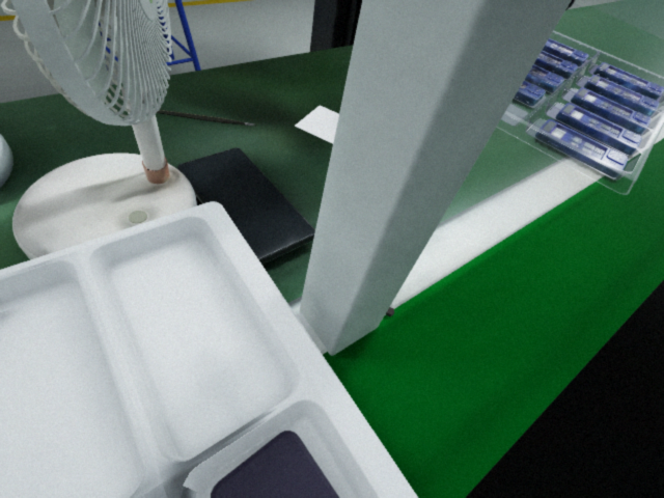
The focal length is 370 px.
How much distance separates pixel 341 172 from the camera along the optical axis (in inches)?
7.61

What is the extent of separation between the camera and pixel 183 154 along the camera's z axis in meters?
0.434

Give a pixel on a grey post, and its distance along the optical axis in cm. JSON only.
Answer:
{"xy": [440, 102], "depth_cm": 12.9}

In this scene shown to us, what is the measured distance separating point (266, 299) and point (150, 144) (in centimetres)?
17.5

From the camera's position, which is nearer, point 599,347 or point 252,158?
point 599,347

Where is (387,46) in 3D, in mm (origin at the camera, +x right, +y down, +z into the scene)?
(21, -76, 138)

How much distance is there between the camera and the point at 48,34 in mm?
163

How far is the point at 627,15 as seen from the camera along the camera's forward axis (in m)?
1.118

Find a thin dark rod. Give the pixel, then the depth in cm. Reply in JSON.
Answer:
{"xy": [185, 114], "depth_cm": 47.8}

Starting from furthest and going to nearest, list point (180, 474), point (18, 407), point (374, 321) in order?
1. point (374, 321)
2. point (18, 407)
3. point (180, 474)

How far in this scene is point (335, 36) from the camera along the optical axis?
3.306 ft

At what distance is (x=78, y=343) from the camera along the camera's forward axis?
0.236m

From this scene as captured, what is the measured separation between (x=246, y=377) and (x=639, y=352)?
373 millimetres

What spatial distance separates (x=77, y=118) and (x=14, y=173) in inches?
4.18

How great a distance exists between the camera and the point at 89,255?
25.3 cm

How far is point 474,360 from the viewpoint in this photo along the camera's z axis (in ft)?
1.070

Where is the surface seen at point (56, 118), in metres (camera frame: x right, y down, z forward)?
(-0.328, -0.155, 0.439)

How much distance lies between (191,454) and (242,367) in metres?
0.055

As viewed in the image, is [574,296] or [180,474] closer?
[180,474]

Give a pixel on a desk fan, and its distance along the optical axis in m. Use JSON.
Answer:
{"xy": [71, 49], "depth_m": 0.181}
